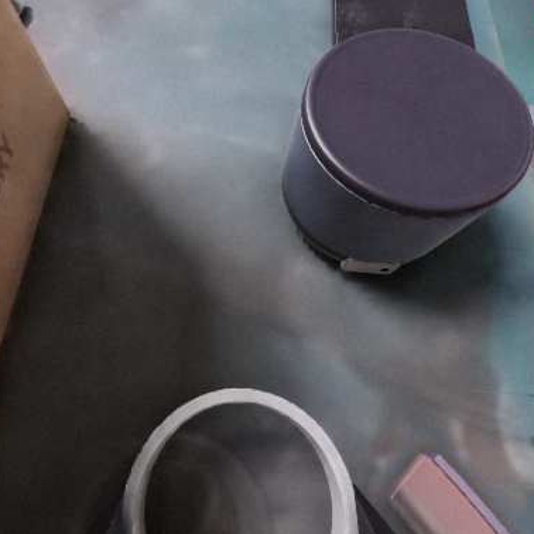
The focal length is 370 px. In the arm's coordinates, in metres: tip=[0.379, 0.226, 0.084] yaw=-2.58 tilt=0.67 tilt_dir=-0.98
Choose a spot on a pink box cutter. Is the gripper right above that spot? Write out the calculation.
Pink box cutter: pixel (448, 531)
Where the gripper would land: (239, 472)
Error right in the picture ≈ 0.066 m
Error up in the picture ≈ -0.015 m
Picture right, in the arm's axes = (cos(yaw), sin(yaw)) = (cos(-2.58), sin(-2.58)) = (-0.846, -0.533)
Picture up, in the arm's axes = (-sin(yaw), cos(yaw)) = (0.533, -0.846)
Move = error right × picture right + error up × picture up = 0.066 × (-0.846, -0.533) + (-0.015) × (0.533, -0.846) = (-0.064, -0.022) m
Goal = tip + move = (0.379, 0.226) + (-0.064, -0.022) = (0.315, 0.204) m
Length of the move = √((-0.064)² + (-0.022)²) = 0.068 m
Lined up (within 0.02 m)? 0.068 ≥ 0.02, so no
